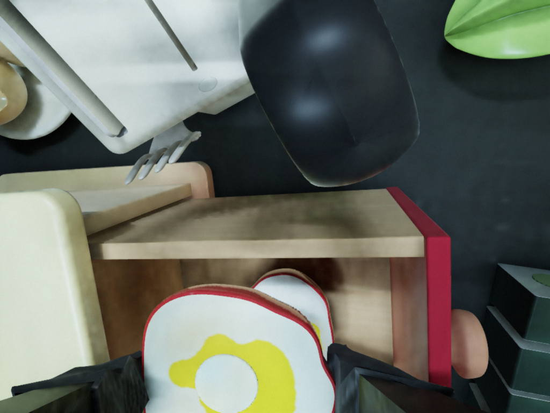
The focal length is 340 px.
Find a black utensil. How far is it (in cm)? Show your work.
Position in the image: (297, 76)
Opposite edges: (261, 105), (398, 52)
Apparent span = sqrt((398 - 261)^2 + (105 - 52)^2) = 147 px
Real span ≈ 1.1 cm
Depth = focal length * real span / apparent span = 340 * 1.1 / 147 = 2.5 cm
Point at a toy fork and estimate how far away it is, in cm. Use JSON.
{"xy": [178, 133], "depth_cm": 11.3}
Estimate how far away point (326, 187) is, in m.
0.185
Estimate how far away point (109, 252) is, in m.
0.107
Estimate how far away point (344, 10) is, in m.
0.023
